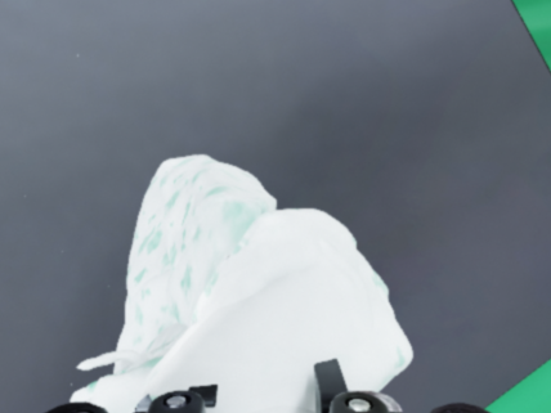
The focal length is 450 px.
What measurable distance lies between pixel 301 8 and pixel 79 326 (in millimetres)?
366

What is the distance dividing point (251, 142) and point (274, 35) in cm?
9.8

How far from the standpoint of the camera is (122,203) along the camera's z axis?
0.421 meters

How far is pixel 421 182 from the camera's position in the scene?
1.498ft

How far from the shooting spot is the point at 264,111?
0.415 meters

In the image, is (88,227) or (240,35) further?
(88,227)

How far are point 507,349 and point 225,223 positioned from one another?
0.484m

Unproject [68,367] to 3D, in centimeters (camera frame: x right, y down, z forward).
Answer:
(-20.4, 15.7, 46.0)

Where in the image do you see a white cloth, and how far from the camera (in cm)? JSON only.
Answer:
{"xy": [240, 296], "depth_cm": 13.7}

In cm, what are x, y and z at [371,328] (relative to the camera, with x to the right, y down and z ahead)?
(3.0, 3.8, 14.4)

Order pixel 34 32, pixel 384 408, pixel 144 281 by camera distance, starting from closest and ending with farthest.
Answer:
1. pixel 384 408
2. pixel 144 281
3. pixel 34 32

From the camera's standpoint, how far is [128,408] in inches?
6.38

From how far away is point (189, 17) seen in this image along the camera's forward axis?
0.383 metres

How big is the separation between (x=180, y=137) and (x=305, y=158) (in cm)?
11.9

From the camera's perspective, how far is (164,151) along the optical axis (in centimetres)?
41.2

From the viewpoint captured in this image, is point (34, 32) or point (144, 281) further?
point (34, 32)

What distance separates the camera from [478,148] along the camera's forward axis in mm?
455

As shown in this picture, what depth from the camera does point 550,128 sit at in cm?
46.0
